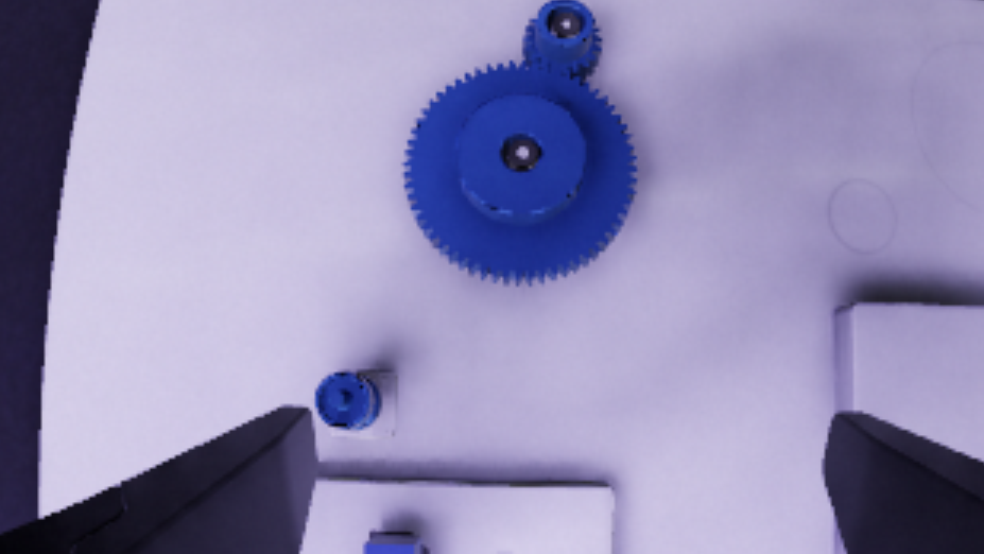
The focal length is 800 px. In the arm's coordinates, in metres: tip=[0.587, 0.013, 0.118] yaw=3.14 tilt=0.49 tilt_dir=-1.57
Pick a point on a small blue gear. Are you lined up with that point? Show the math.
Small blue gear: pixel (568, 49)
Going straight down, the gripper lands at: (545, 439)
Error right in the image ~ 0.005 m
Error up in the image ~ 0.102 m
Image right, in the arm's axes = (cos(yaw), sin(yaw)) = (cos(3.14), sin(3.14)) = (-1.000, 0.002)
Image up, in the arm's axes = (-sin(yaw), cos(yaw)) = (-0.002, -1.000)
Move = error right * image right + error up * image up = 0.005 * (-1.000, 0.002) + 0.102 * (-0.002, -1.000) = (-0.005, -0.102) m
New position = tip + move = (0.587, 0.013) + (-0.005, -0.102) = (0.582, -0.089) m
Length of the move = sqrt((-0.005)**2 + (-0.102)**2) = 0.102 m
Lined up (within 0.02 m)? 0.102 >= 0.02, so no
